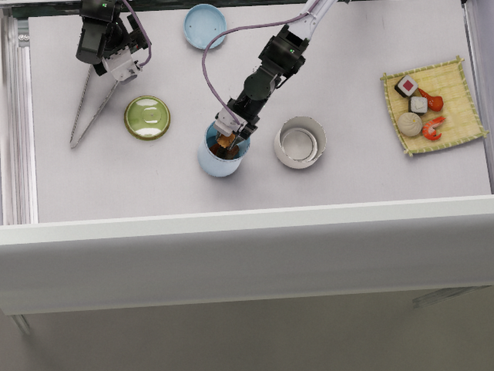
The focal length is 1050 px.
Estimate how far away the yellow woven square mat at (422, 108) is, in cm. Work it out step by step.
True size ≈ 21.3 cm
Endpoints: (390, 116), (471, 96)
Apparent size = √((471 - 390)² + (116 - 96)²) = 83 px
Depth = focal length × true size / apparent size = 1050 × 21.3 / 83 = 269.5 cm
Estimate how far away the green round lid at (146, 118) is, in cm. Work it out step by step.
True size ≈ 11.3 cm
Endpoints: (124, 118), (170, 118)
Apparent size = 170 - 124 = 46 px
Depth = focal length × true size / apparent size = 1050 × 11.3 / 46 = 257.9 cm
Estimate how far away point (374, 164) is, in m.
2.565
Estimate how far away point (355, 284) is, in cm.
236.4
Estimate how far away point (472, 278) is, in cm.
241.5
